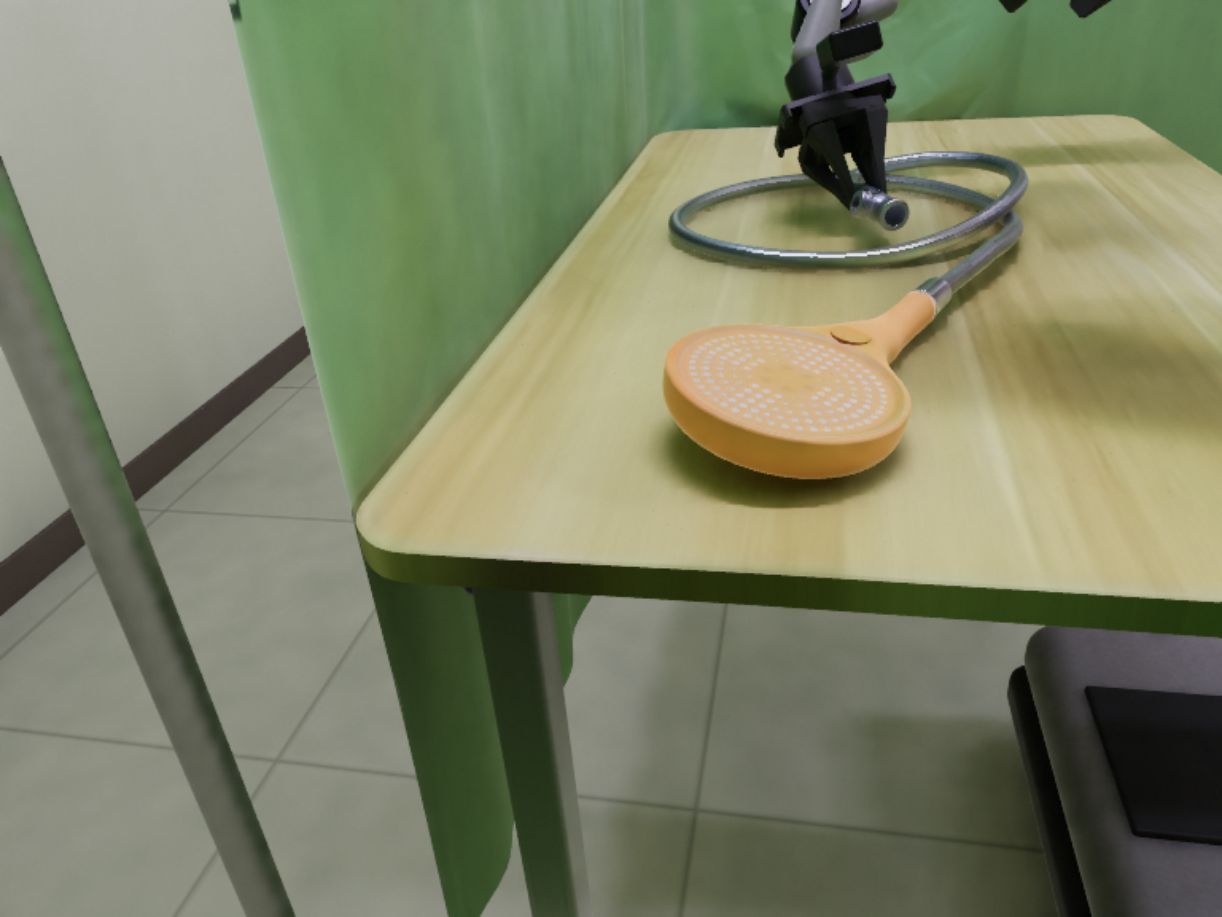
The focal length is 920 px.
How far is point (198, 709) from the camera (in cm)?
41.4
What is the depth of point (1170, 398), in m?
0.516
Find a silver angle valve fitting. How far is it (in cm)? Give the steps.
Pixel: (896, 212)
Edges: (851, 199), (907, 219)
Size in pixels = √((907 - 851)² + (219 - 199)²) = 59 px
Real size ≈ 5.0 cm
Distance = focal length × real size / size in pixels = 920 × 5.0 / 59 = 78.0 cm
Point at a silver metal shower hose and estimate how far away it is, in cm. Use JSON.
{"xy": [788, 260], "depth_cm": 74.4}
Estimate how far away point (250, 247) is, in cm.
237.1
